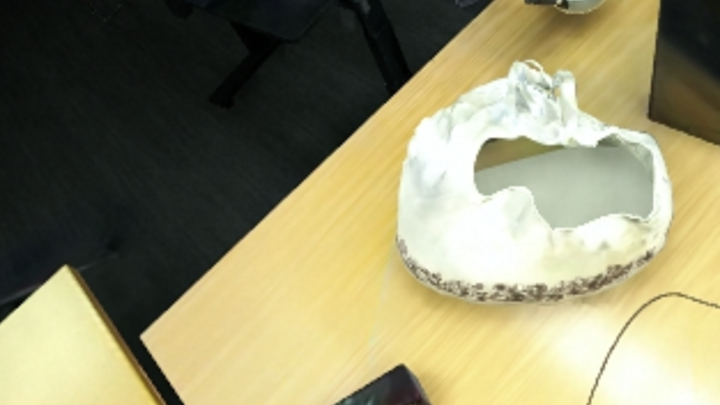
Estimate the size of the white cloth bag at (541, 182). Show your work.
True span ≈ 36.1 cm
Edges: (400, 182), (671, 182)
Span in pixels = 671 − 400 = 271 px
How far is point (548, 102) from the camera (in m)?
0.797
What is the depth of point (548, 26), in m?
1.095
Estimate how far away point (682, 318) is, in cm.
77.4
